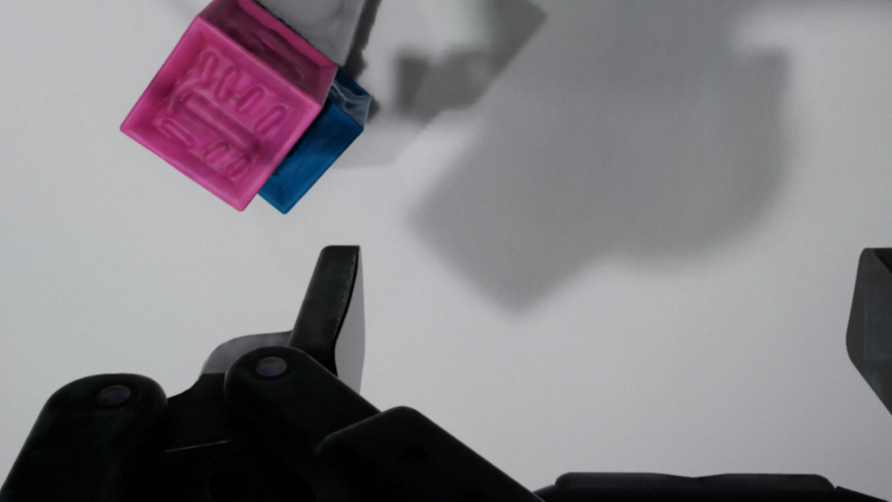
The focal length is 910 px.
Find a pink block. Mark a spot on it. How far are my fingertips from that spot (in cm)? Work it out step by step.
Where the fingertips would meet: at (595, 257), depth ≈ 17.2 cm
Pink block: at (241, 123), depth ≈ 32.9 cm
Ahead = object depth − fingertip depth = 32.9 − 17.2 = 15.7 cm
Right of the fingertips ≈ -10.0 cm
Down from the fingertips ≈ -3.6 cm
Straight-line distance = √(ahead² + right² + down²) = √(15.7² + (-10.0)² + (-3.6)²) = 19.0 cm
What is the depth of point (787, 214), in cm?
45.6
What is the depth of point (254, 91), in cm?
32.4
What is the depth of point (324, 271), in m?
0.146
